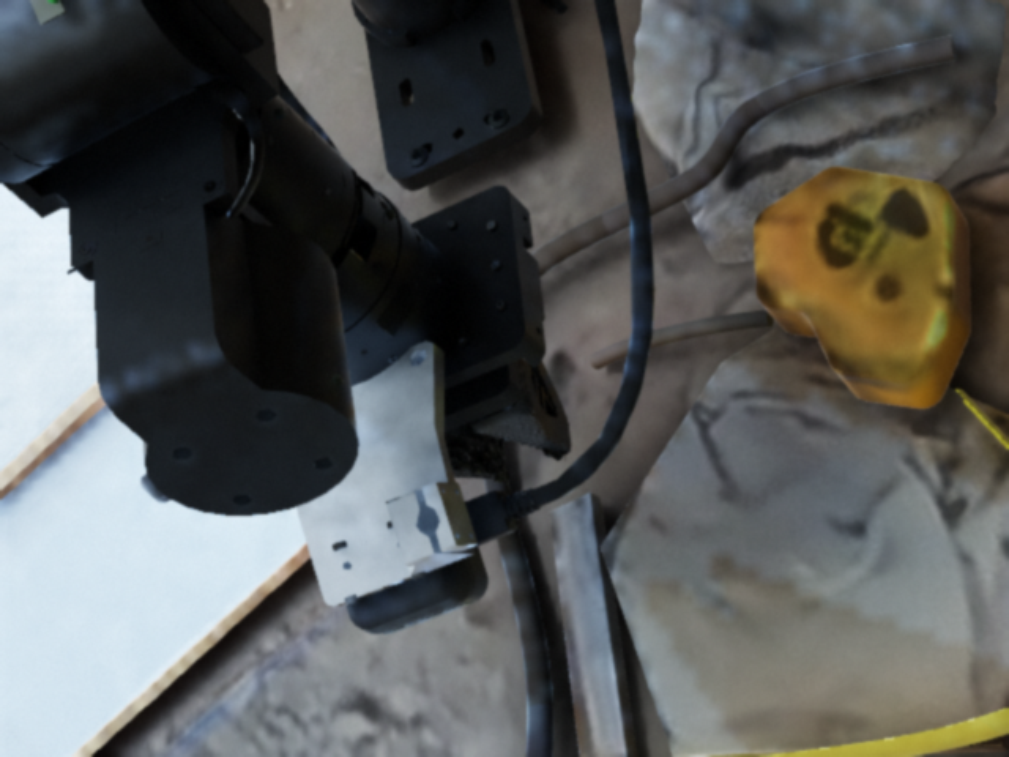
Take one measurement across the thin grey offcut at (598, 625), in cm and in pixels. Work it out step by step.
Actual size ≈ 1.9 cm
Endpoints: (564, 630), (617, 623)
Size in the image = √((617 − 564)² + (630 − 623)²) = 53 px
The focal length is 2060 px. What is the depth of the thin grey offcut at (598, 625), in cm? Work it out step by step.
Distance = focal length × actual size ÷ size in the image = 2060 × 1.9 ÷ 53 = 73.8 cm
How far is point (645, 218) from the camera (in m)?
0.608
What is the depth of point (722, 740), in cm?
69.2
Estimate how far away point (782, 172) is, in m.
0.783
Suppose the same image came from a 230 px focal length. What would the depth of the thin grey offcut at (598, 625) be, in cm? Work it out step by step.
Distance = focal length × actual size ÷ size in the image = 230 × 1.9 ÷ 53 = 8.2 cm
